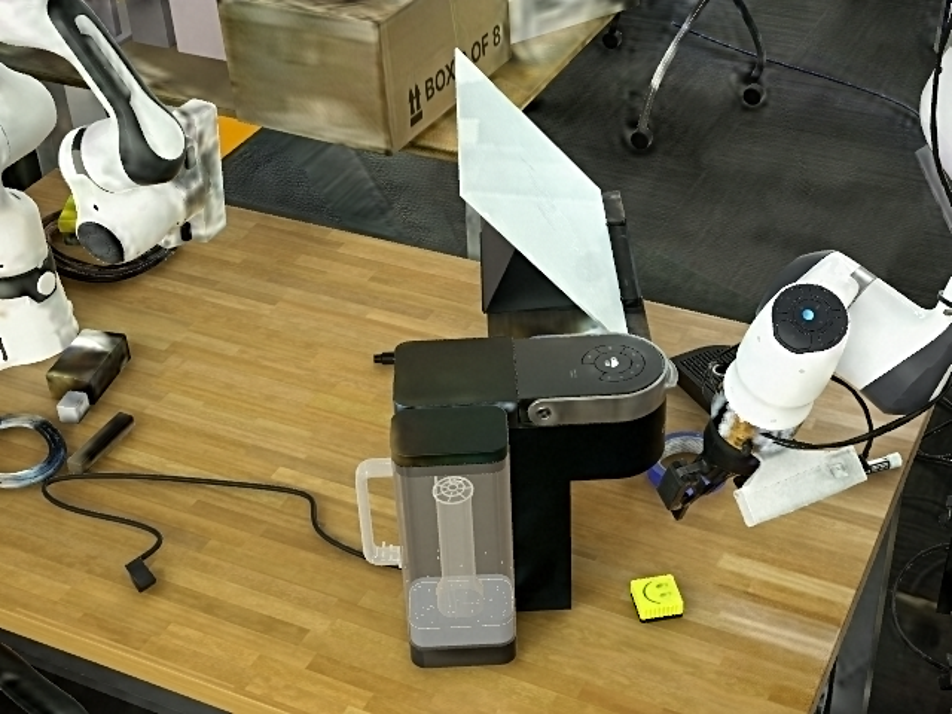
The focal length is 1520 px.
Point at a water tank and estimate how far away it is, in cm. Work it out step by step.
Position in the image: (475, 557)
Edge pixels: (364, 555), (513, 549)
Apparent size = √((513 - 364)² + (555 - 549)²) = 149 px
Actual size ≈ 16.2 cm
Depth = focal length · actual size / apparent size = 1520 · 16.2 / 149 = 165.3 cm
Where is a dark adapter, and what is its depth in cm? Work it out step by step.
Position in the image: (91, 356)
Edge pixels: (66, 348), (110, 383)
Apparent size = √((110 - 66)² + (383 - 348)²) = 56 px
Actual size ≈ 8.1 cm
Depth = focal length · actual size / apparent size = 1520 · 8.1 / 56 = 219.9 cm
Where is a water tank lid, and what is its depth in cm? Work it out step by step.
Position in the image: (481, 442)
Edge pixels: (389, 439), (508, 433)
Apparent size = √((508 - 389)² + (439 - 433)²) = 119 px
Actual size ≈ 12.1 cm
Depth = focal length · actual size / apparent size = 1520 · 12.1 / 119 = 154.6 cm
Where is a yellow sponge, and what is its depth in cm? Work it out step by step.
Position in the image: (661, 598)
Edge pixels: (633, 602), (679, 595)
Apparent size = √((679 - 633)² + (602 - 595)²) = 47 px
Actual size ≈ 5.3 cm
Depth = focal length · actual size / apparent size = 1520 · 5.3 / 47 = 171.4 cm
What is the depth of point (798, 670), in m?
1.674
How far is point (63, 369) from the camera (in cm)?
211.8
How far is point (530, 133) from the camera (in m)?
2.042
